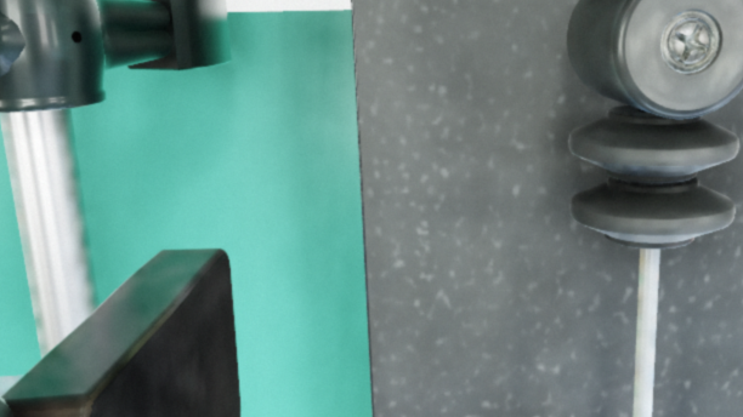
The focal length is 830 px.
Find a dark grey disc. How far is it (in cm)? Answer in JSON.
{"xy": [628, 201], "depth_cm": 15.3}
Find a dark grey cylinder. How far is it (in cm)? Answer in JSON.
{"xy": [670, 35], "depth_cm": 14.0}
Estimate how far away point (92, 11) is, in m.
0.20
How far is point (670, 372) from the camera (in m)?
0.20
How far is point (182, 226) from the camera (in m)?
0.29
